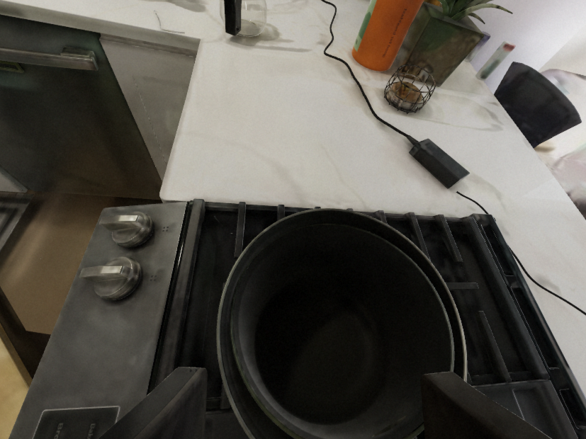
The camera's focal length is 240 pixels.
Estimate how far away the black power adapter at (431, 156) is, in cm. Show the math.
Physical span ≈ 15.4 cm
Opposite edges: (408, 136), (459, 181)
Apparent span = sqrt((459 - 408)^2 + (181 - 136)^2) = 68 px
Depth = focal length * physical span / apparent span = 240 * 15.4 / 68 = 54.4 cm
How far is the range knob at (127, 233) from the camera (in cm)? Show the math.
Physical span ≈ 4.6 cm
Opposite edges: (124, 214), (129, 247)
Apparent span = sqrt((129 - 124)^2 + (247 - 214)^2) = 33 px
Depth = focal length * physical span / apparent span = 240 * 4.6 / 33 = 33.5 cm
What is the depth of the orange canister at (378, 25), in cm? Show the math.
Physical span ≈ 12.5 cm
Opposite edges: (363, 18), (404, 38)
Apparent span = sqrt((404 - 363)^2 + (38 - 18)^2) = 46 px
Depth = focal length * physical span / apparent span = 240 * 12.5 / 46 = 65.2 cm
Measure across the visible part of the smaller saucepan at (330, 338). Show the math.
Physical span ≈ 16.6 cm
Opposite edges: (231, 338), (453, 338)
Apparent span = 453 - 231 = 222 px
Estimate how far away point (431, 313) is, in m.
0.200
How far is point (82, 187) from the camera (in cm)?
111.8
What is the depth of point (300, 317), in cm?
28.8
